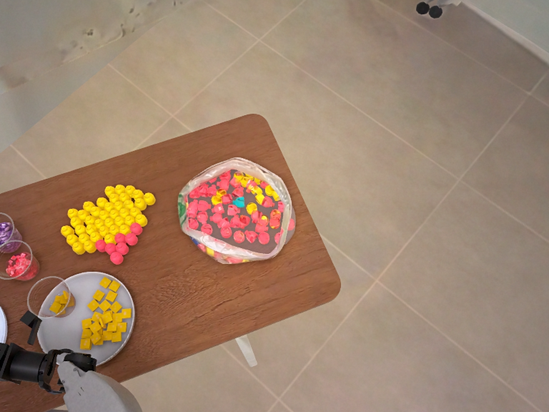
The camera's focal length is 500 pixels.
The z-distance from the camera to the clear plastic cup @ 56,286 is 120cm.
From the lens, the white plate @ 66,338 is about 119cm away.
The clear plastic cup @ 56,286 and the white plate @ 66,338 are 13cm apart.
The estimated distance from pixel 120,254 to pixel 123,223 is 8cm.
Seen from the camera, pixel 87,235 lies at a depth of 128cm.
